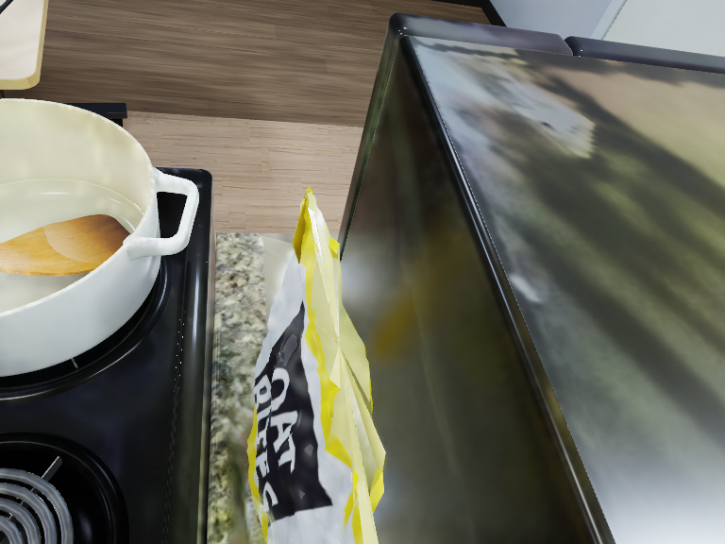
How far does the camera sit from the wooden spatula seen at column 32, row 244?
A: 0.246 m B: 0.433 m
B

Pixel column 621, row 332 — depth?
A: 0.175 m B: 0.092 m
A

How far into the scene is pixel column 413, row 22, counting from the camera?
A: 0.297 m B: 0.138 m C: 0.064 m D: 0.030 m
A

